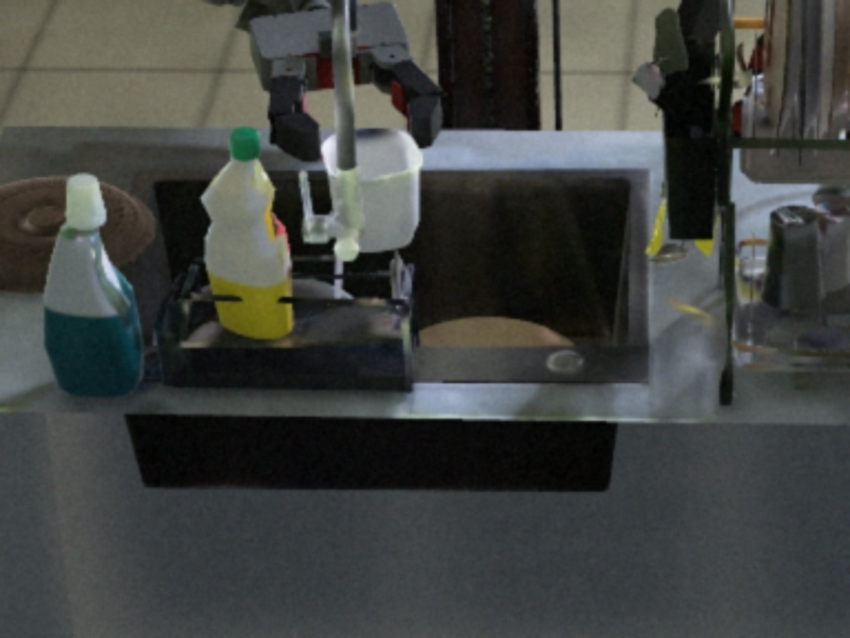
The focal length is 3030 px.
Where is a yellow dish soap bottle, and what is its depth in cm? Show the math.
Location: (244, 251)
Edge pixels: (206, 251), (287, 245)
Size in the image = sqrt((287 - 206)^2 + (251 - 245)^2) = 81 px
Real size: about 8.8 cm
Distance = focal length * real size / size in the image = 3030 * 8.8 / 81 = 329.2 cm
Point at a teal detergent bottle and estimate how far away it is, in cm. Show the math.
Location: (87, 344)
Edge pixels: (44, 311), (136, 311)
Size in the image = 136 - 44 = 92 px
Real size: about 10.0 cm
Distance = focal length * real size / size in the image = 3030 * 10.0 / 92 = 329.3 cm
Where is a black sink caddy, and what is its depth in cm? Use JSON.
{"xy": [224, 359], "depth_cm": 333.5}
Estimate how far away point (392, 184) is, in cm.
330.8
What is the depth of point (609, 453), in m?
3.438
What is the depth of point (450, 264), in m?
3.740
